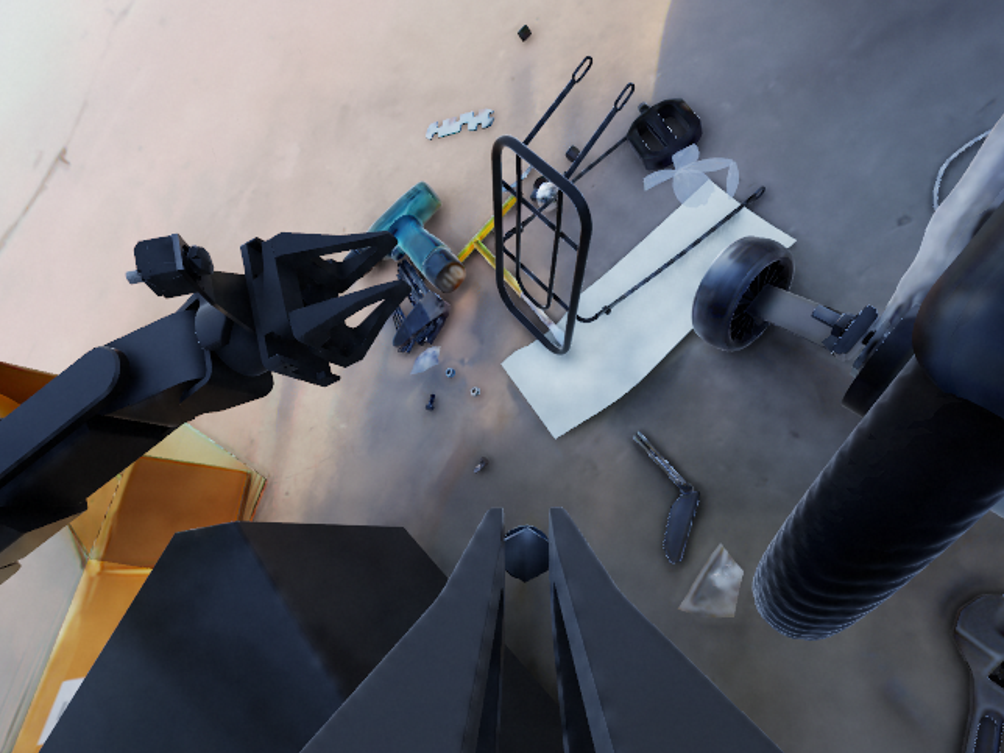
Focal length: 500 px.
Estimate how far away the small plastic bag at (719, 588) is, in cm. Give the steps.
Real size ~ 5.9 cm
Edge pixels: (702, 617), (735, 562)
Size in pixels = sqrt((735 - 702)**2 + (617 - 562)**2) = 64 px
Distance from the camera = focal length * real size / size in pixels = 500 * 5.9 / 64 = 46.1 cm
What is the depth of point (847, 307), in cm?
47.2
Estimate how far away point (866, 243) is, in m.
0.477
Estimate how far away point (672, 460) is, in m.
0.515
